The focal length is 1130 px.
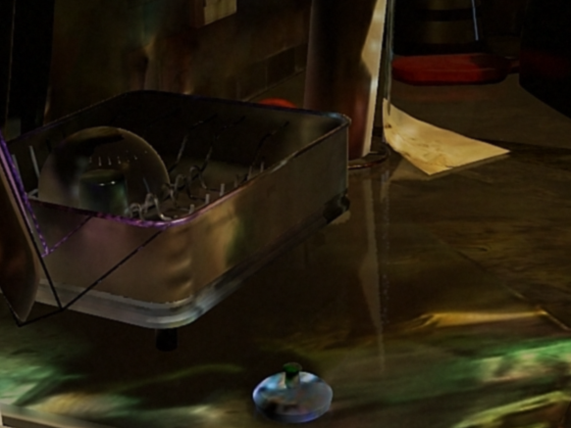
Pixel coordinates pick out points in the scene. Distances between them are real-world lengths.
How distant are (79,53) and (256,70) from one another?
452mm

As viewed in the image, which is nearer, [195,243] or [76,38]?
[195,243]

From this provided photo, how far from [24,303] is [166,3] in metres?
0.77

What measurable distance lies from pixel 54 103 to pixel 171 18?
259 mm

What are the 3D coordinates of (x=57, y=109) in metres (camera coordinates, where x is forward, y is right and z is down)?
(1.219, -0.246, -0.113)

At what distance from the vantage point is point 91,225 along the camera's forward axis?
34.01 inches

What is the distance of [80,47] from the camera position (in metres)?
1.24

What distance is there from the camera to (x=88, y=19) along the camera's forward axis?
4.103 ft

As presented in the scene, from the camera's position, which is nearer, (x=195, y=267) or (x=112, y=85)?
(x=195, y=267)

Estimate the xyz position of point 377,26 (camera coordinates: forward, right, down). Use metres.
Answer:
(1.306, 0.105, -0.215)

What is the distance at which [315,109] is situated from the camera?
1334 mm

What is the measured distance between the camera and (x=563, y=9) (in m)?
1.52

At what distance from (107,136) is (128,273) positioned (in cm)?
18.0

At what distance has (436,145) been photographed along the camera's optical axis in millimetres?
1415

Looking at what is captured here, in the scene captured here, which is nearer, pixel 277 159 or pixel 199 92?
pixel 277 159

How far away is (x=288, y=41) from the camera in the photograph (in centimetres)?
174.6

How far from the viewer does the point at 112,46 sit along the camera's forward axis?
130.1 cm
